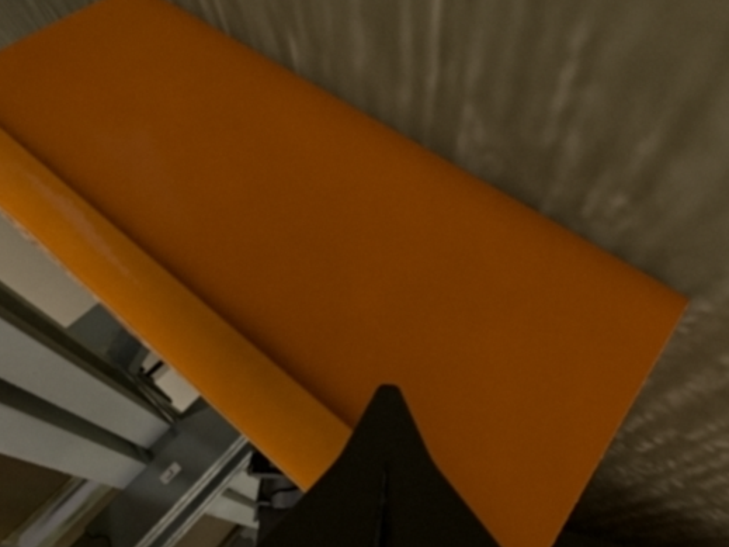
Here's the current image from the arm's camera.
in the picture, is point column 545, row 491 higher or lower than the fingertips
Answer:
Point column 545, row 491 is lower in the picture.
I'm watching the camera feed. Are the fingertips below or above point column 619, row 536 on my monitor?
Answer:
The fingertips appear above point column 619, row 536 in the 2D image.
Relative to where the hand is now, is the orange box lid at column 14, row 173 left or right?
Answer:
Looks like left.
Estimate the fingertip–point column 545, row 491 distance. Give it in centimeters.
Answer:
8.7 centimetres, roughly.
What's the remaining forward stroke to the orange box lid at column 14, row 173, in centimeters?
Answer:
13.9 centimetres or so.
